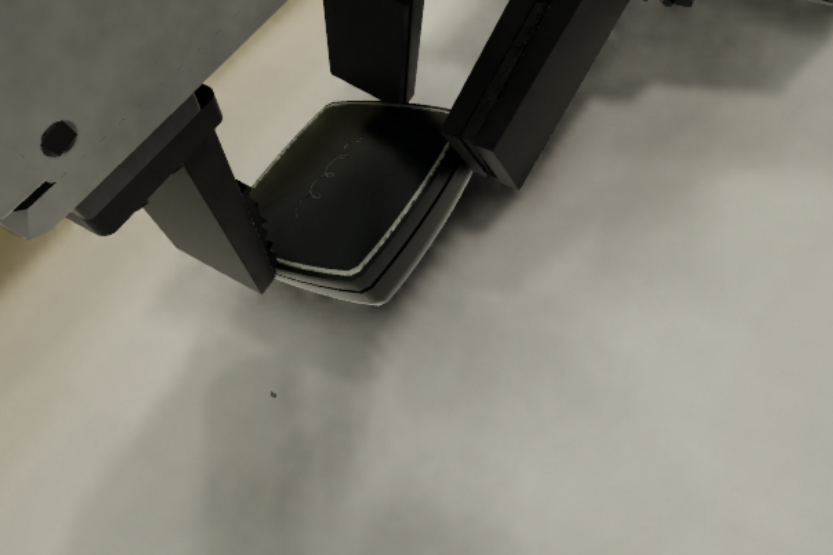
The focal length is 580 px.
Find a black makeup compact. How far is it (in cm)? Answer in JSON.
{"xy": [354, 221], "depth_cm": 16.3}
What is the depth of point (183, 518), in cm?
14.8
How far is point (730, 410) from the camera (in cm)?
12.5
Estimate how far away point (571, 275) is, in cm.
15.8
